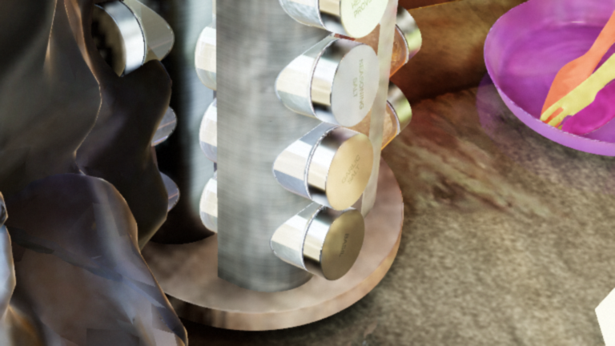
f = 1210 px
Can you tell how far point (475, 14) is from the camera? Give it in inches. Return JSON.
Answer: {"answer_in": 38.8}
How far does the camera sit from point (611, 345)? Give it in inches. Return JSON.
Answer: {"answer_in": 27.6}
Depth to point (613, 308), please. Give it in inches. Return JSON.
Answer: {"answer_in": 28.0}
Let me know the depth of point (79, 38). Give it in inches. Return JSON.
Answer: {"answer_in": 23.1}
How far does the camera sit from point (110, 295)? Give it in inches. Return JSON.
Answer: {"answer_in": 23.7}
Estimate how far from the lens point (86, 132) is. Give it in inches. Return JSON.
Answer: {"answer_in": 24.0}
